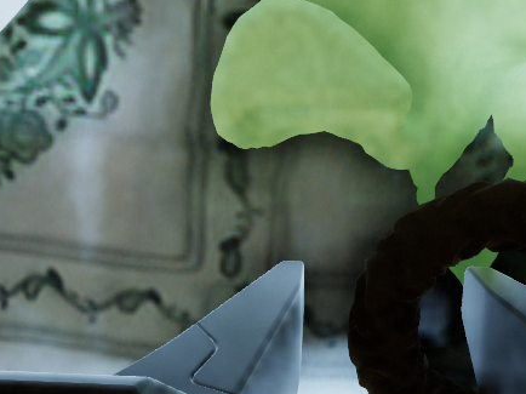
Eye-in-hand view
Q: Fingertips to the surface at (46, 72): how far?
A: 7.6 centimetres.
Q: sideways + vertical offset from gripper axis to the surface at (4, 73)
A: 7.3 centimetres to the left; 4.0 centimetres up.
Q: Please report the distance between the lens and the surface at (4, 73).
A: 10.9 centimetres.
